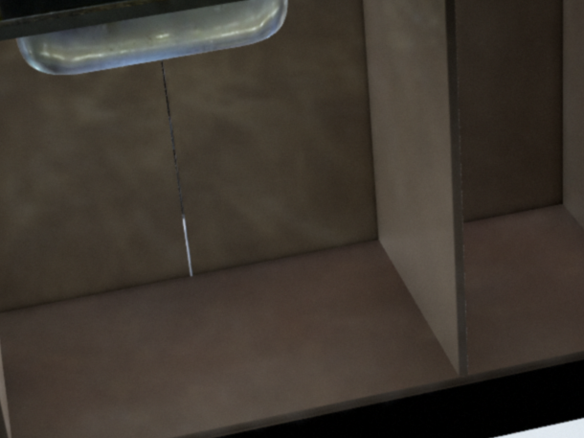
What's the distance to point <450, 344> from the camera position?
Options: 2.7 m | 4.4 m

2.7 m

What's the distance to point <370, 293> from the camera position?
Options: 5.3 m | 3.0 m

3.0 m

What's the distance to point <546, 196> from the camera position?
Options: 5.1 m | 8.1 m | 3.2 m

3.2 m

